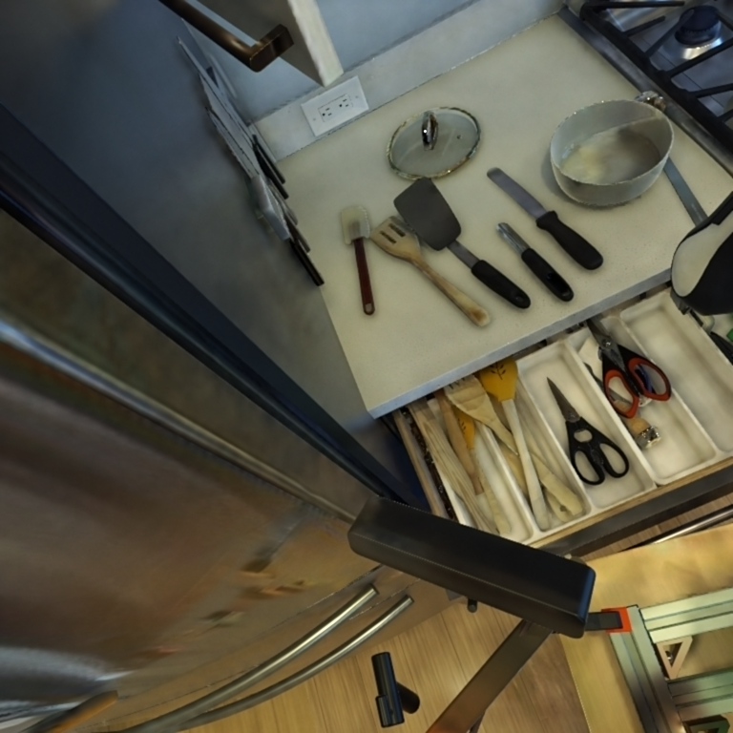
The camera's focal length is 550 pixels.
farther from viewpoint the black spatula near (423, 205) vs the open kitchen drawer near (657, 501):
the black spatula
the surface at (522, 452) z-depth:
86.2 centimetres
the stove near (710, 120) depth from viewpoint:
83.8 centimetres
